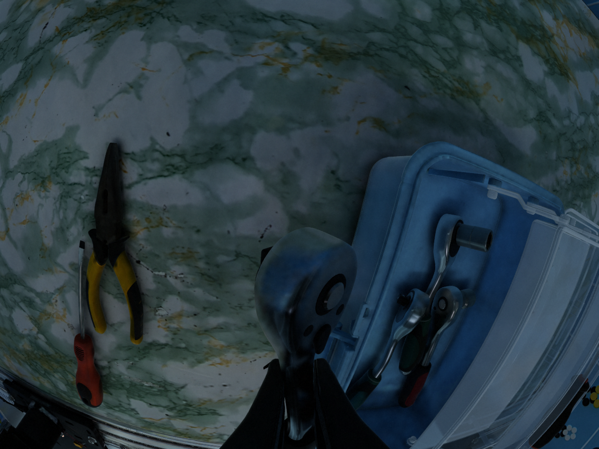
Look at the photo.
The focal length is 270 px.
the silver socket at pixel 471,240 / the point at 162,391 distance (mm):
314
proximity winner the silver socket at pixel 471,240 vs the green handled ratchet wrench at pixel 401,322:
silver socket
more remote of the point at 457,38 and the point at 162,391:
point at 162,391
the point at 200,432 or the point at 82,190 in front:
point at 82,190
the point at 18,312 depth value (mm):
183
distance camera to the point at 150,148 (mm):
166
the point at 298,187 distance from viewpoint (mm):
183
